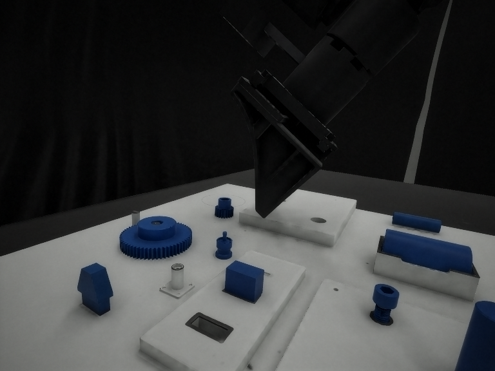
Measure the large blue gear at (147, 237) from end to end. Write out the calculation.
True size ≈ 6.0 cm
Edge pixels: (119, 240), (191, 235)
Size in the image = √((191 − 119)² + (240 − 235)²) = 72 px
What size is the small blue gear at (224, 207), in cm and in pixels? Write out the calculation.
True size ≈ 2.2 cm
Edge pixels: (215, 207), (233, 207)
Size in the image = 233 − 215 = 18 px
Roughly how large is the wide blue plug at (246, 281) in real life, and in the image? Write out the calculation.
True size ≈ 2.5 cm
Edge pixels: (225, 274), (262, 287)
Size in the image = √((262 − 225)² + (287 − 274)²) = 39 px
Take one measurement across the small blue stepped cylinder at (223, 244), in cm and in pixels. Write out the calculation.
True size ≈ 2.4 cm
Edge pixels: (223, 259), (224, 231)
Size in the image = √((224 − 223)² + (259 − 231)²) = 28 px
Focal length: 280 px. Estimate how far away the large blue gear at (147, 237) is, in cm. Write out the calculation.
Depth = focal length × true size ÷ size in the image = 280 × 6.0 ÷ 72 = 23.3 cm
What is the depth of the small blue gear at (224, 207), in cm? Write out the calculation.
Depth = focal length × true size ÷ size in the image = 280 × 2.2 ÷ 18 = 34.2 cm
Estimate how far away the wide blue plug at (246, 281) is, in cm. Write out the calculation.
Depth = focal length × true size ÷ size in the image = 280 × 2.5 ÷ 39 = 17.9 cm
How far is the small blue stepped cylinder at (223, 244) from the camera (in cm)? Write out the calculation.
Depth = focal length × true size ÷ size in the image = 280 × 2.4 ÷ 28 = 24.0 cm
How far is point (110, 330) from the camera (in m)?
0.15
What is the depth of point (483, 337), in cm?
10.9
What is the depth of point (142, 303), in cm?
17.6
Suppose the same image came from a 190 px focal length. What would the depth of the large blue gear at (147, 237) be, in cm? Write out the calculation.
Depth = focal length × true size ÷ size in the image = 190 × 6.0 ÷ 72 = 15.8 cm
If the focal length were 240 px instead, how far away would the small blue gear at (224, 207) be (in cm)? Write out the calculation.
Depth = focal length × true size ÷ size in the image = 240 × 2.2 ÷ 18 = 29.3 cm
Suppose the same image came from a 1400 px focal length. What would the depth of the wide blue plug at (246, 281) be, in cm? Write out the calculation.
Depth = focal length × true size ÷ size in the image = 1400 × 2.5 ÷ 39 = 89.7 cm
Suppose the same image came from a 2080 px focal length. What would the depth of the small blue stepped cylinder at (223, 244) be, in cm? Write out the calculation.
Depth = focal length × true size ÷ size in the image = 2080 × 2.4 ÷ 28 = 178.3 cm
